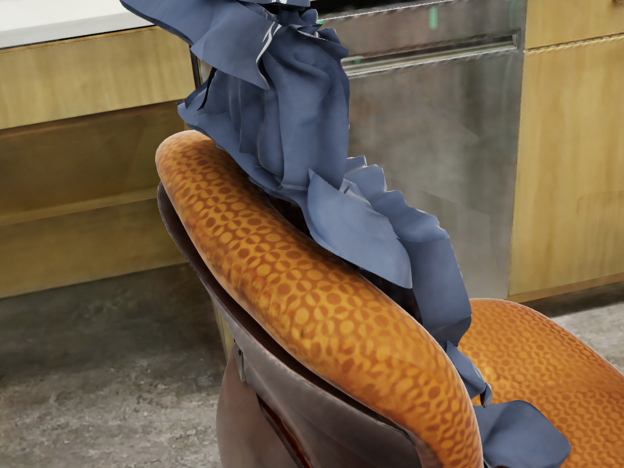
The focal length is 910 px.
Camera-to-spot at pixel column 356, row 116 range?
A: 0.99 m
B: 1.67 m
B
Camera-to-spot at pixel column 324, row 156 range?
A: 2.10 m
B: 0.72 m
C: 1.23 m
B
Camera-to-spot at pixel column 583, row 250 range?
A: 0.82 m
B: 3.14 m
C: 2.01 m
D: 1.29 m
C
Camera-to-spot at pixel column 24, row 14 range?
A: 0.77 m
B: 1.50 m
B
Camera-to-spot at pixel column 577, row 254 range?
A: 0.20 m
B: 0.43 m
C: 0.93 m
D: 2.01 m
D
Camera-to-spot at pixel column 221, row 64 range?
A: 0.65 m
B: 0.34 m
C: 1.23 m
A
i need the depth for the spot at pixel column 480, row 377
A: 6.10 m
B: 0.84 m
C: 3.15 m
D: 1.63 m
B
